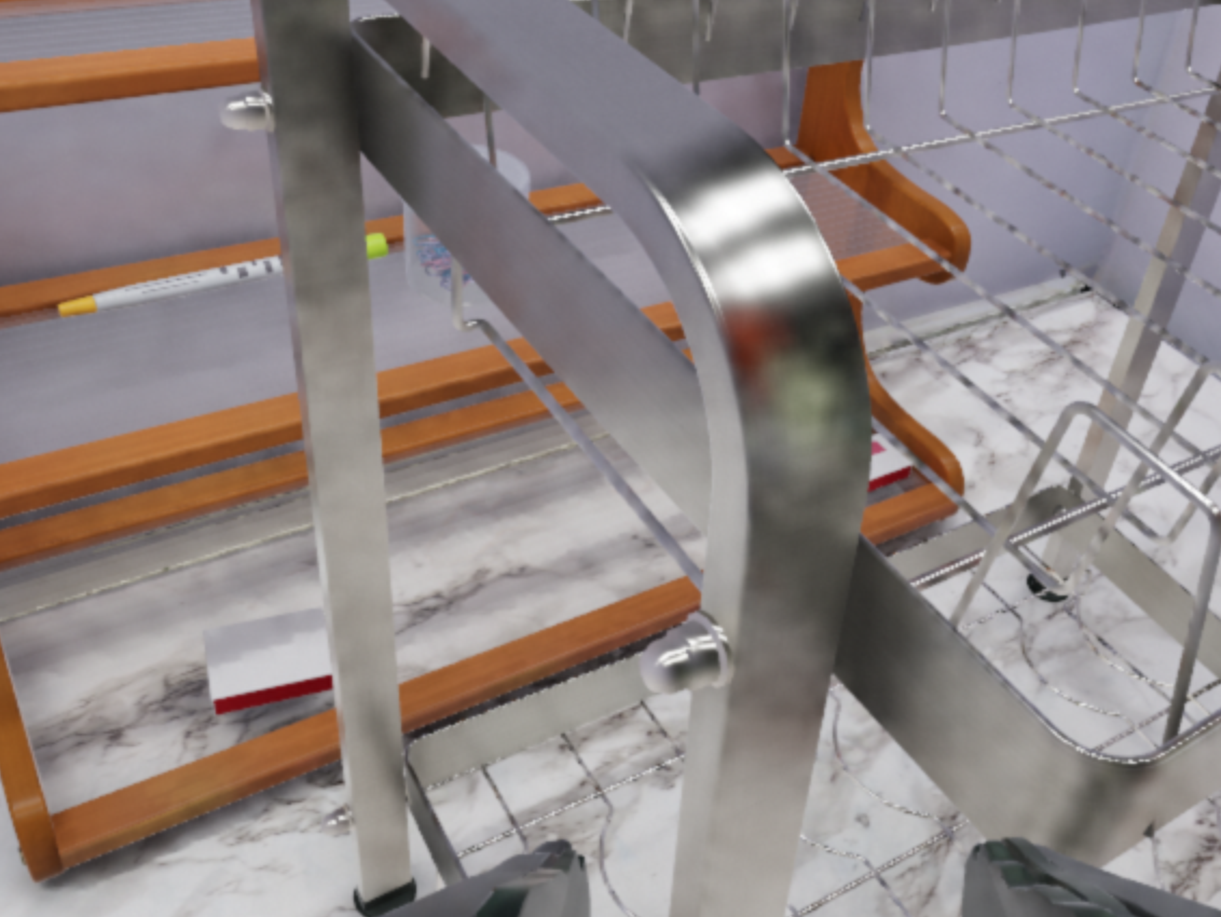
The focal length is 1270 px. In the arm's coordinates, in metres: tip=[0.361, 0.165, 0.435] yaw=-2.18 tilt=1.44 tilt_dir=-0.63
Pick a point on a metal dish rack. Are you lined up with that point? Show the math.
Metal dish rack: at (646, 147)
Where the gripper would land if lowered vertically: below the picture
Error right in the picture ≈ -0.021 m
Error up in the picture ≈ 0.084 m
Picture right, in the arm's axes = (cos(yaw), sin(yaw)) = (cos(-2.18), sin(-2.18)) = (-0.572, -0.820)
Picture up, in the arm's axes = (-sin(yaw), cos(yaw)) = (0.820, -0.572)
Move = error right × picture right + error up × picture up = -0.021 × (-0.572, -0.820) + 0.084 × (0.820, -0.572) = (0.081, -0.031) m
Goal = tip + move = (0.361, 0.165) + (0.081, -0.031) = (0.442, 0.134) m
Length of the move = √(0.081² + (-0.031)²) = 0.087 m
Lined up (within 0.02 m)? 0.087 ≥ 0.02, so no
